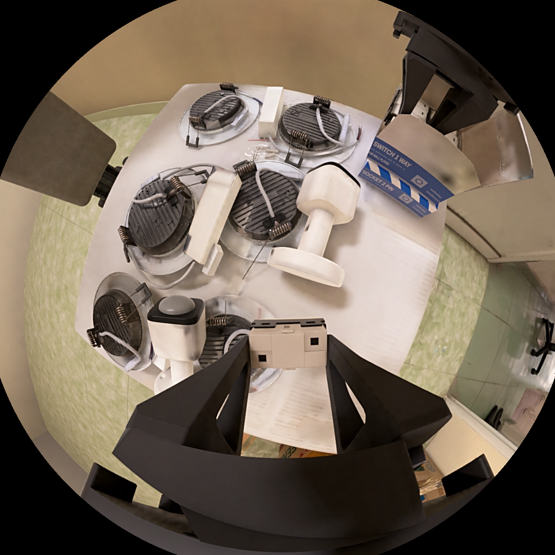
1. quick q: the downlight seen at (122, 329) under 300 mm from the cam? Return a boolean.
true
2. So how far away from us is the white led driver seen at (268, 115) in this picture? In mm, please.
178 mm
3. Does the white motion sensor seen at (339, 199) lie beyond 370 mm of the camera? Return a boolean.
false
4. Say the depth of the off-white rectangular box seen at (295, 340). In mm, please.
98 mm
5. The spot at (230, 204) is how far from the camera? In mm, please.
174 mm
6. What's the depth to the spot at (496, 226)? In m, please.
0.452 m
